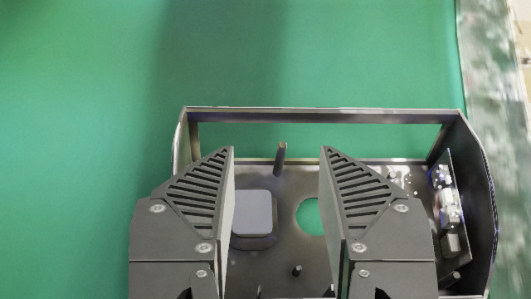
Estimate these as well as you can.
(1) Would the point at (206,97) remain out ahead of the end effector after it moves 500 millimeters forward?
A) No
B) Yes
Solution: A
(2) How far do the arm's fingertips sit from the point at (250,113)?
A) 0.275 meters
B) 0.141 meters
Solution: B
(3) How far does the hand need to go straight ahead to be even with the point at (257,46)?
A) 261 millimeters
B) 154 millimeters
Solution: A
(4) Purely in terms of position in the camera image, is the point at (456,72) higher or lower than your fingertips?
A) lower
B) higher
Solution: B
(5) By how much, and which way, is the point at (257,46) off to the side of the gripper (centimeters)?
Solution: left: 1.1 centimeters
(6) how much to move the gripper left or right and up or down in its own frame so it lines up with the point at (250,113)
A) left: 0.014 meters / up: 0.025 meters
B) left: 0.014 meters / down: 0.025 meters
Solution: B
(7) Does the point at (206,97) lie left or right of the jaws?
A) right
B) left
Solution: B
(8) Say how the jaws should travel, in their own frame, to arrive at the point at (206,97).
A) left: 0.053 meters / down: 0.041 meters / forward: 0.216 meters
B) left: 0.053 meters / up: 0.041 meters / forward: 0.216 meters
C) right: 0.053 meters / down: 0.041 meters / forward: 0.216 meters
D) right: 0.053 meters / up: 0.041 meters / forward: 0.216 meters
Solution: A
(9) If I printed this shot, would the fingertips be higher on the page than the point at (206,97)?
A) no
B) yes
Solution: A
